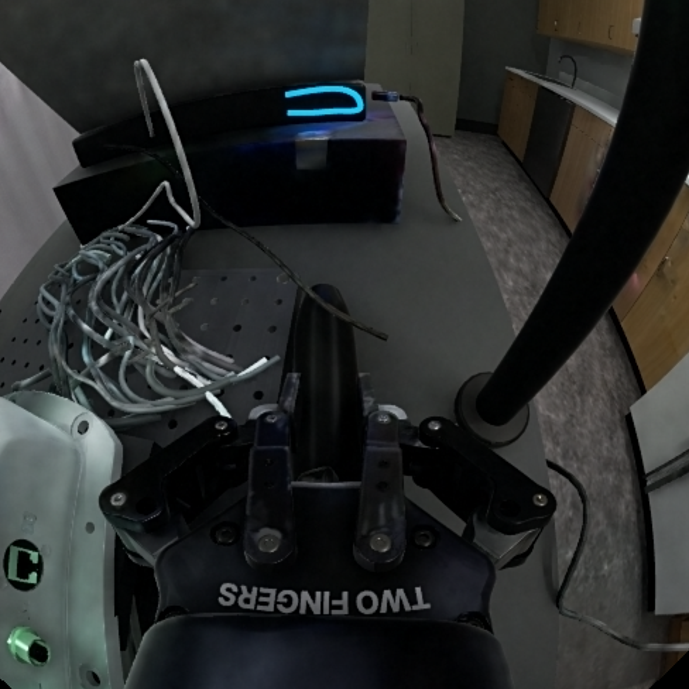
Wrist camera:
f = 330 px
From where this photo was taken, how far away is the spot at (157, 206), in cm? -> Maybe 29.6cm.
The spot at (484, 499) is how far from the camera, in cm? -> Depth: 10.2cm.
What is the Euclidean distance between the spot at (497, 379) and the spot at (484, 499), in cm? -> roughly 7.7cm
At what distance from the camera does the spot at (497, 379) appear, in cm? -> About 16.2cm.
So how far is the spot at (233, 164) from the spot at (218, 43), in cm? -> About 12.0cm, straight-line.
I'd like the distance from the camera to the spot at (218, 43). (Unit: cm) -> 18.8cm or so.
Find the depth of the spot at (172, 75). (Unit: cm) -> 21.4cm from the camera.
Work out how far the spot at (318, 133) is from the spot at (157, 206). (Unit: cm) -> Around 18.6cm, point to point.
